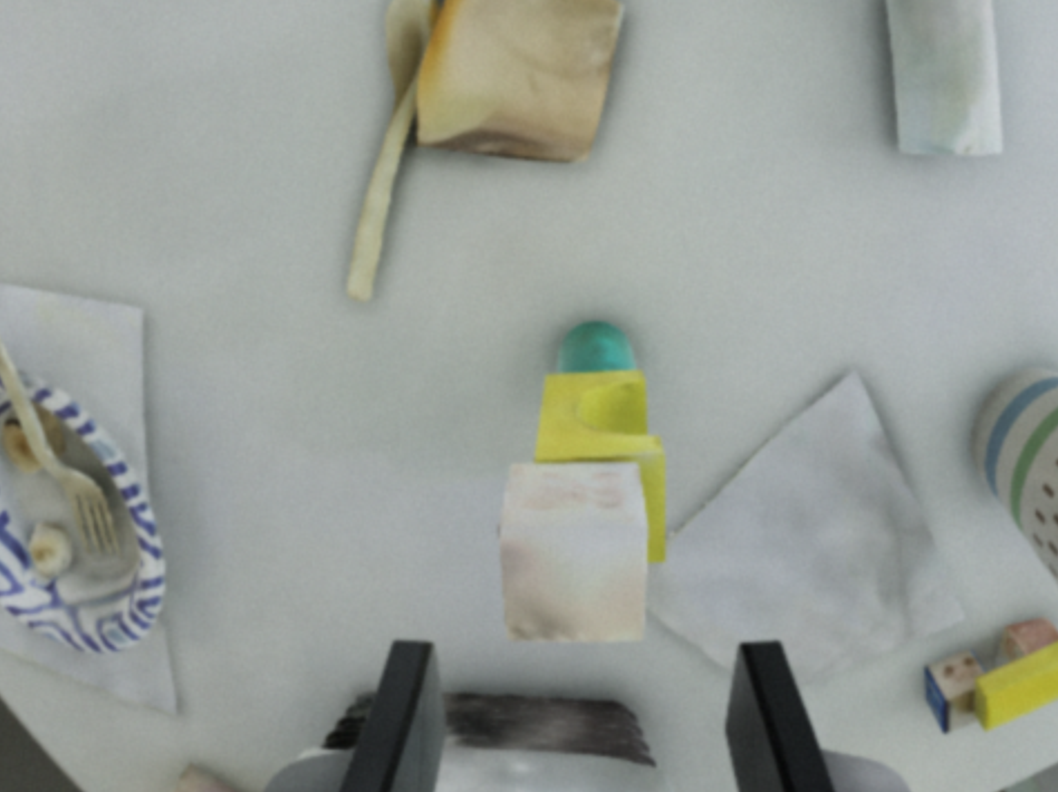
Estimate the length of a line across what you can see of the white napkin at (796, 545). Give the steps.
True span ≈ 13.0 cm
Opposite edges: (649, 614), (912, 493)
Apparent span = sqrt((912 - 649)^2 + (614 - 493)^2) = 289 px
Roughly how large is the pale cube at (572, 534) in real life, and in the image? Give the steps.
True span ≈ 3.8 cm
Opposite edges: (572, 464), (572, 642)
Apparent span = 642 - 464 = 178 px
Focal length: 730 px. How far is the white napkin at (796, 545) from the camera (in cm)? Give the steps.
Distance from the camera = focal length * true span / apparent span = 730 * 13.0 / 289 = 32.8 cm
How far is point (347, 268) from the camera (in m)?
0.267
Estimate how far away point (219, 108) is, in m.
0.243
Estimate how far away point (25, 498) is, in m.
0.301
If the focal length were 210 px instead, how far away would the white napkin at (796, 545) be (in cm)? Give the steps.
Distance from the camera = focal length * true span / apparent span = 210 * 13.0 / 289 = 9.4 cm
